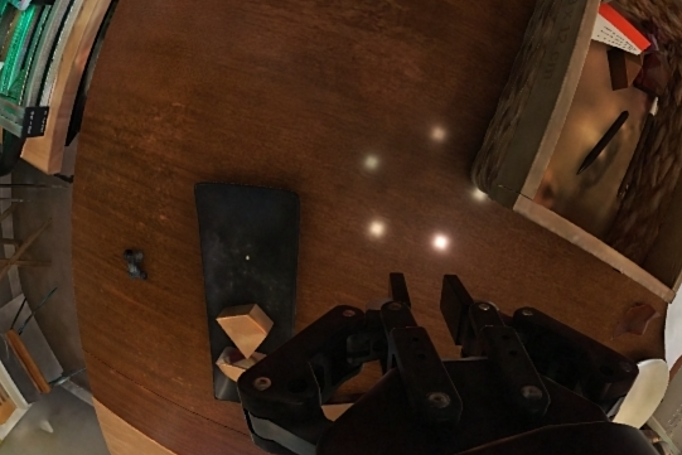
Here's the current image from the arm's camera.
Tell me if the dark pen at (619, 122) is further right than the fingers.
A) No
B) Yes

B)

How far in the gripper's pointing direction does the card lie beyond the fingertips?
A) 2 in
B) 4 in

B)

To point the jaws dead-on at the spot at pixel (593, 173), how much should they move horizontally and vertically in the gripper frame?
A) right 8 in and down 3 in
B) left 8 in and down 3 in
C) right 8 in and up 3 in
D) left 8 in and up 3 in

C)

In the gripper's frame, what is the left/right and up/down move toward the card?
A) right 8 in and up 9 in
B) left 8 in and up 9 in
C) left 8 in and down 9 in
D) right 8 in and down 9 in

A)

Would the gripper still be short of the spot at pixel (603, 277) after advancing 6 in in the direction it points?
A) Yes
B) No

B)

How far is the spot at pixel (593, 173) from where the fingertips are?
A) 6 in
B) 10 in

B)

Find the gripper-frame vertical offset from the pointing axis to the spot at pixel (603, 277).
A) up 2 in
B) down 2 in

B)

